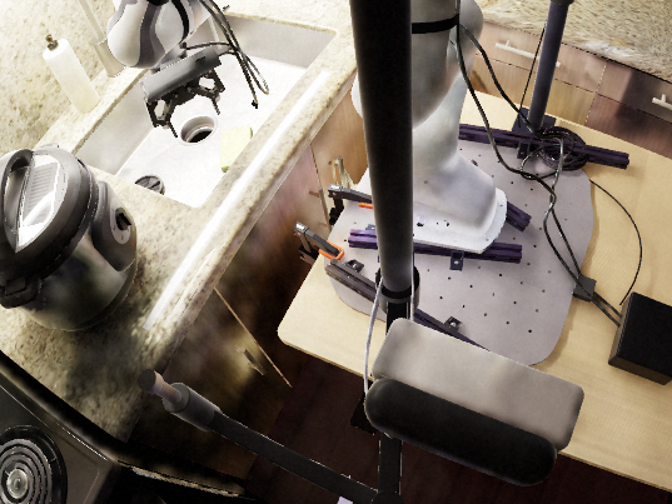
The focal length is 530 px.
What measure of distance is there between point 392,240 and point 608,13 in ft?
3.38

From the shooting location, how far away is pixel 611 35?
1027 mm

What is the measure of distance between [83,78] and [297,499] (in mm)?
1250

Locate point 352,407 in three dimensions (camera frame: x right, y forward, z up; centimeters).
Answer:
(4.5, 155.1, -46.9)

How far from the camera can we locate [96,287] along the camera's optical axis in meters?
0.74

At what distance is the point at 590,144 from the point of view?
101.1 cm

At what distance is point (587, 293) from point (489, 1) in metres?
0.73

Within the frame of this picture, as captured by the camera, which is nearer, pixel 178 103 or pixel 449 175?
pixel 449 175

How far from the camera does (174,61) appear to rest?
828mm

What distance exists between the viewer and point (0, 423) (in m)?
0.70

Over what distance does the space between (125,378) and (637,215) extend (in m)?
0.97

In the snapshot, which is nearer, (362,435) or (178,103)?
(178,103)

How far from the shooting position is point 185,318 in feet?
2.65

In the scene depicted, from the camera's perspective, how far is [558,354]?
2.646 ft

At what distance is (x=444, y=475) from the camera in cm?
140.8

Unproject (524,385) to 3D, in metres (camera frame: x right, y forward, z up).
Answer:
(0.154, 0.403, -0.109)

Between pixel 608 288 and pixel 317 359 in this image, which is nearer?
pixel 608 288
